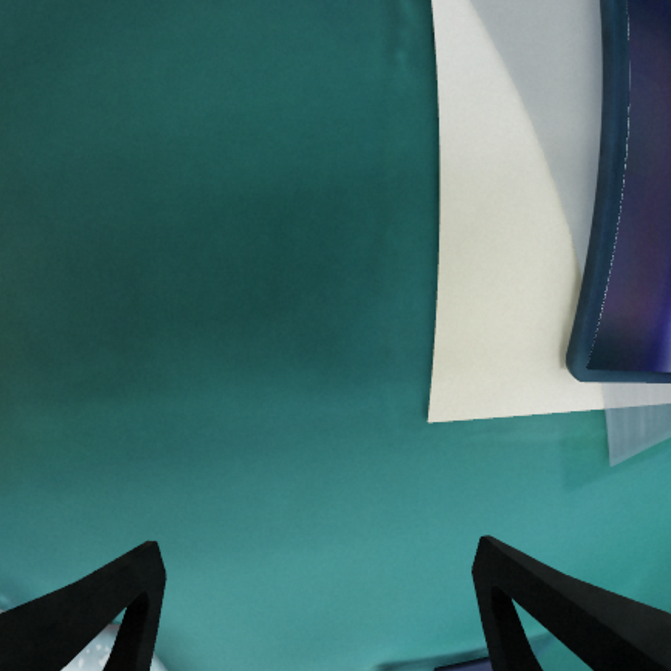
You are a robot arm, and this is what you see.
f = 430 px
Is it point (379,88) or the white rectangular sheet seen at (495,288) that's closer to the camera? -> Point (379,88) is nearer the lens.
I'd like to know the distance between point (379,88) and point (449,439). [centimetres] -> Somewhere around 13.7 cm.
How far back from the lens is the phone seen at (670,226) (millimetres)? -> Its depth is about 130 mm.
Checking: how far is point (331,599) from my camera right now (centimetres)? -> 21.5 cm, roughly.
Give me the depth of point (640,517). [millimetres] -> About 216 mm.
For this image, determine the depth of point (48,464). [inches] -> 6.4 in.
